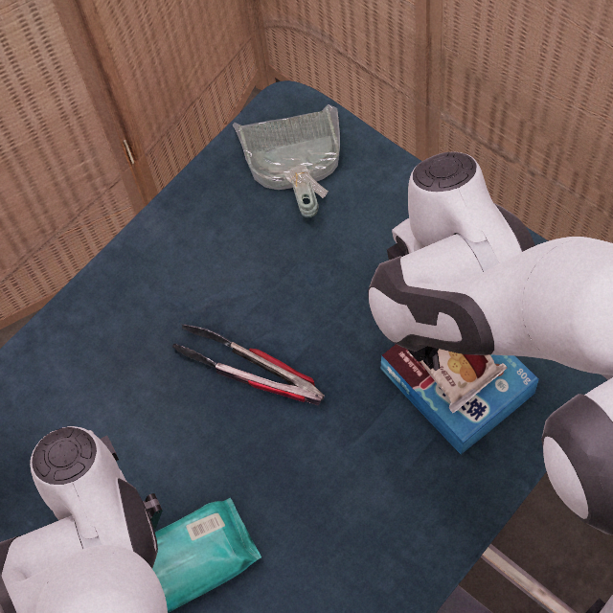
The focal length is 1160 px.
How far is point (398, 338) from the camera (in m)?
1.207
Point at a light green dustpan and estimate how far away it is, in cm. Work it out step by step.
Position in the image: (281, 143)
Edge pixels: (252, 174), (339, 157)
Size in pixels = sqrt((339 - 252)**2 + (174 - 157)**2) = 89 px
Actual size ~ 13.4 cm
Distance from the camera = focal length * actual size / size in pixels = 1160 * 13.4 / 89 = 174.7 cm
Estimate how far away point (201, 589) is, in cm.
146.2
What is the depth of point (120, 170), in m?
2.251
